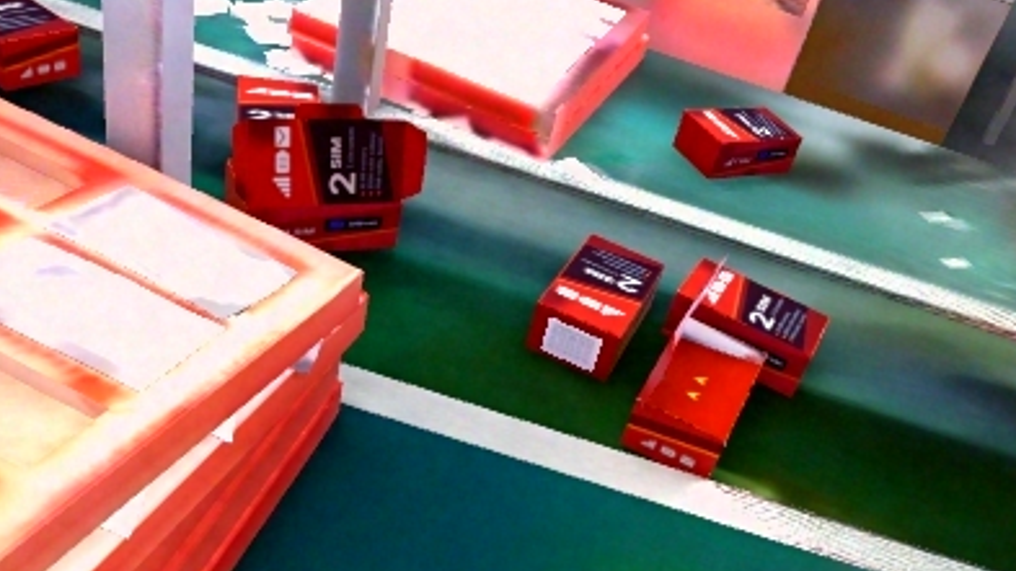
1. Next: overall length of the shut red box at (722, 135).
Approximately 0.17 m
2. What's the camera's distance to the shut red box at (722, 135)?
Approximately 1.26 m
